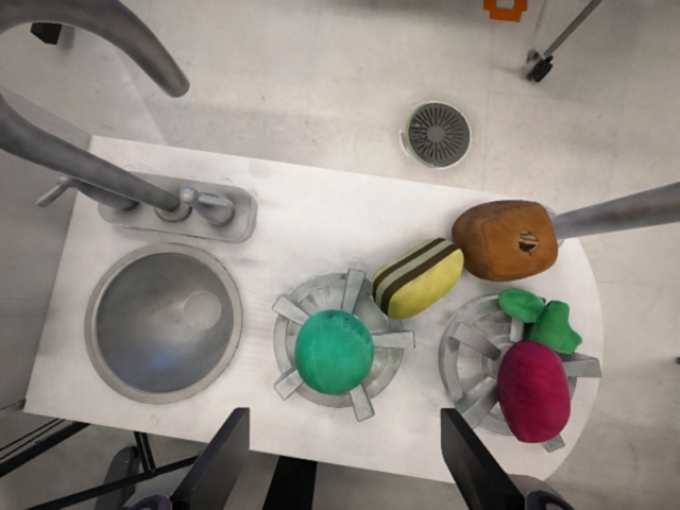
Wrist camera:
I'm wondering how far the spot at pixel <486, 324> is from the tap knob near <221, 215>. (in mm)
285 mm
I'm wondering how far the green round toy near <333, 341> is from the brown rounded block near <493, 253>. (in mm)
148 mm
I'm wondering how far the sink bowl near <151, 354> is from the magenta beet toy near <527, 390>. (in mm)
374 mm
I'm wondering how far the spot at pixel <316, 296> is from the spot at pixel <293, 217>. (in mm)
90 mm
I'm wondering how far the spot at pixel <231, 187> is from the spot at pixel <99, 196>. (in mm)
108 mm
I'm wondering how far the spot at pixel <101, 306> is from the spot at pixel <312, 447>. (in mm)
266 mm
